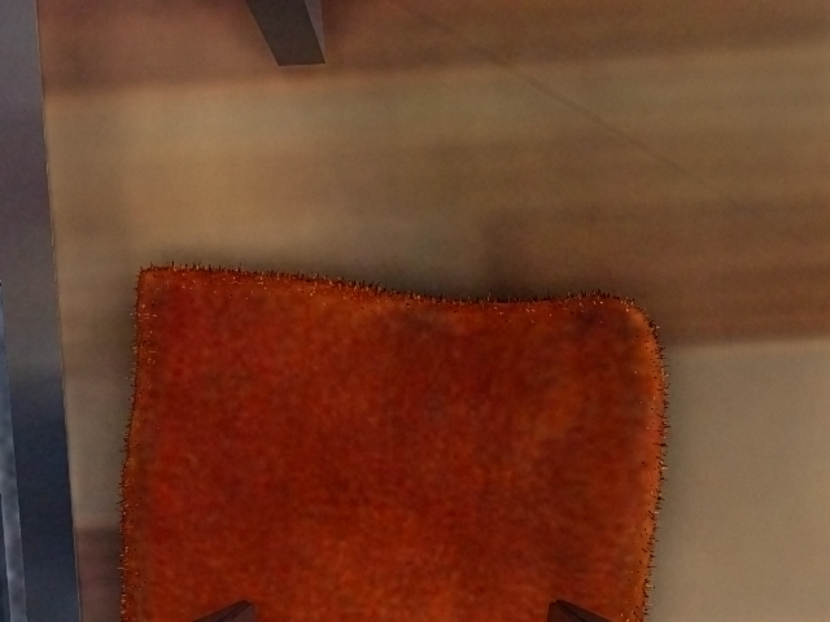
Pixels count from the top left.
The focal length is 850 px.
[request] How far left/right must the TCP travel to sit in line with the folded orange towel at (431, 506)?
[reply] right: 0.6 cm
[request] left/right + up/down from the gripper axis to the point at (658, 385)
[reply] right: 4.5 cm; up: 4.1 cm
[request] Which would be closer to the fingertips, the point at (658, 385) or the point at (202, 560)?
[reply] the point at (202, 560)
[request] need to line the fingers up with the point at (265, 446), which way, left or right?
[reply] left
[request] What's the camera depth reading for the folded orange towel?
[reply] 16.8 cm
